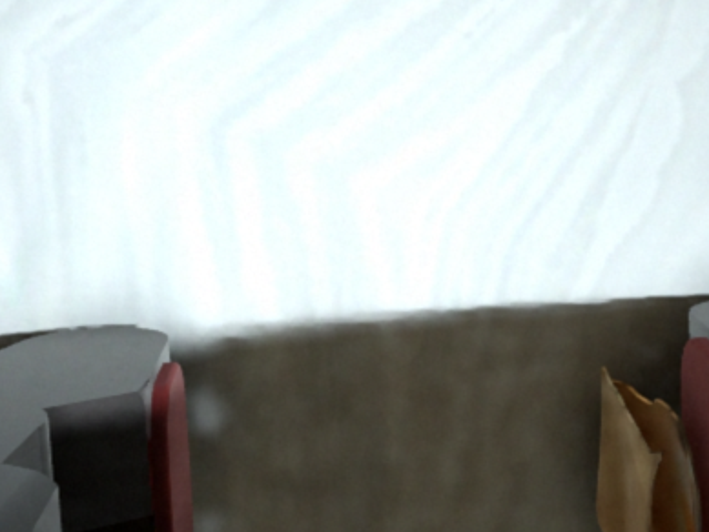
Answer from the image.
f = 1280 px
camera to pixel [587, 509] distance pls
[centimetres] Leave out the unit.
Answer: 23
camera to the folded tan card scrap at [640, 525] distance pls
[centimetres] Leave out the unit.
Answer: 20
camera to pixel [130, 22] distance pls
[centimetres] Leave out the unit.
Answer: 22
camera to pixel [133, 354] distance pls
[centimetres] Leave out the unit.
Answer: 20
camera to pixel [97, 288] distance pls
[centimetres] Leave out the unit.
Answer: 22
camera to pixel [598, 398] distance pls
[centimetres] Leave out the unit.
Answer: 23
How far from the camera would you say pixel [556, 57] is (centimetres)? Leave out the unit.
Answer: 22
